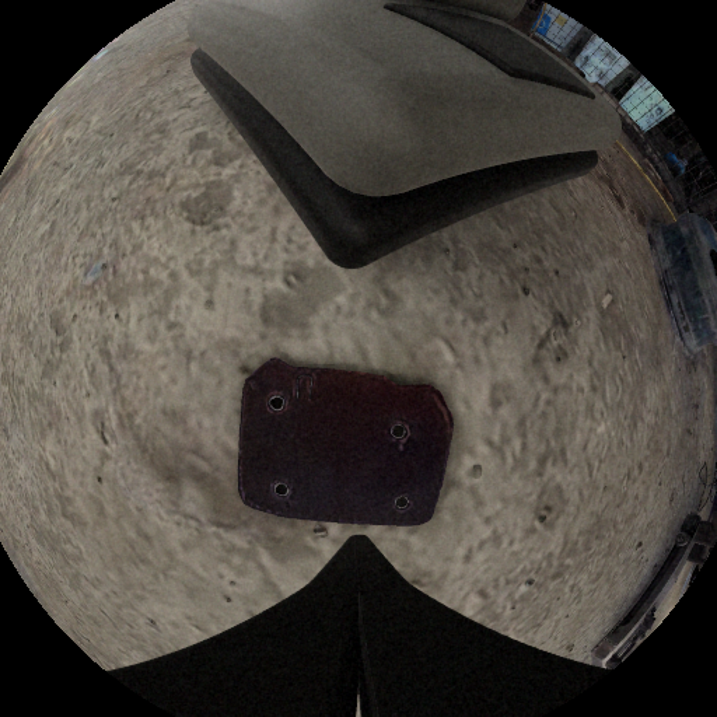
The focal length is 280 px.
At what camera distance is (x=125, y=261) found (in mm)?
245

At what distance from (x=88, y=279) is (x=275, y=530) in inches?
15.52

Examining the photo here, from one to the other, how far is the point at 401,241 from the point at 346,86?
12.3 centimetres

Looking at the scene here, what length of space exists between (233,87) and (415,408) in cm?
38.6

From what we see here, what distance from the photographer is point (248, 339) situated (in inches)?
10.09

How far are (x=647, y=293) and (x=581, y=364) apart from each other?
0.363 m

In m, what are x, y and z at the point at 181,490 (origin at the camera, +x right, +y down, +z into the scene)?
(-0.188, 0.141, 0.229)

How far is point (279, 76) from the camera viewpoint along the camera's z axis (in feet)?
0.319

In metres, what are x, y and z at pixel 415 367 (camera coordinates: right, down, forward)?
(0.057, 0.009, 0.273)

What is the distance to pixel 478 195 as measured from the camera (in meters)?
0.187

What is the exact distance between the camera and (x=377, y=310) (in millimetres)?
275

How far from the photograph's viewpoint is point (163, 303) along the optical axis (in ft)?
0.813

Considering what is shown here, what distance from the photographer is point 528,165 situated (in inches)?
7.57

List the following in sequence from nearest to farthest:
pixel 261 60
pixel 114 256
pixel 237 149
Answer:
pixel 261 60 < pixel 114 256 < pixel 237 149

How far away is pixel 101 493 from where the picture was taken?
210 mm

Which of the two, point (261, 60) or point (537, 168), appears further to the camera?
point (537, 168)

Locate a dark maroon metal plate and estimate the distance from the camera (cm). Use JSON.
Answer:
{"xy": [342, 436], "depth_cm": 24.8}

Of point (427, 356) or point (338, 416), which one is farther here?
point (427, 356)
